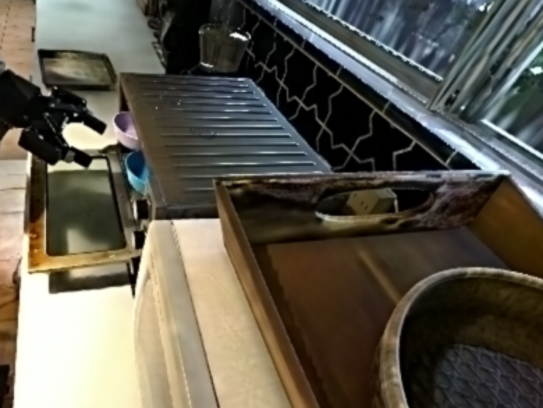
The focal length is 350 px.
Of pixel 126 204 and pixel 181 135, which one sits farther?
pixel 126 204

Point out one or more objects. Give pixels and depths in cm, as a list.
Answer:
- baking tray (88, 64): 127.0 cm

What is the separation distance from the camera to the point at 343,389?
0.266 metres

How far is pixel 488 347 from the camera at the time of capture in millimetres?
339

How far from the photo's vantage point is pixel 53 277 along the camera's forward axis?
22.08 inches

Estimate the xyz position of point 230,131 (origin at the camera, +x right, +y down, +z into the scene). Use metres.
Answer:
(-0.084, -0.124, 0.635)

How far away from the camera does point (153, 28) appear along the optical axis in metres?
1.755

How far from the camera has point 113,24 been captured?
168.1 centimetres

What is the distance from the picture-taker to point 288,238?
1.205ft

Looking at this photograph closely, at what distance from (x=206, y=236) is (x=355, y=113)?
20.71 inches

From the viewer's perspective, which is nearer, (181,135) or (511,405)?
(511,405)

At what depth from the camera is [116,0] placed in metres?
1.992

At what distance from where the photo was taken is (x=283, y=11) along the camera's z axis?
1.085 m

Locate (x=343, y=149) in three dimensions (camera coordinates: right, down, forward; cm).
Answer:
(12.7, -10.7, 81.3)

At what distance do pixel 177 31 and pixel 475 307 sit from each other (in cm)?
116.5

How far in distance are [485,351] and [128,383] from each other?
0.436 m

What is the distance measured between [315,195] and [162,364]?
0.210 metres

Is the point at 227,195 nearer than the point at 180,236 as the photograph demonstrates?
Yes
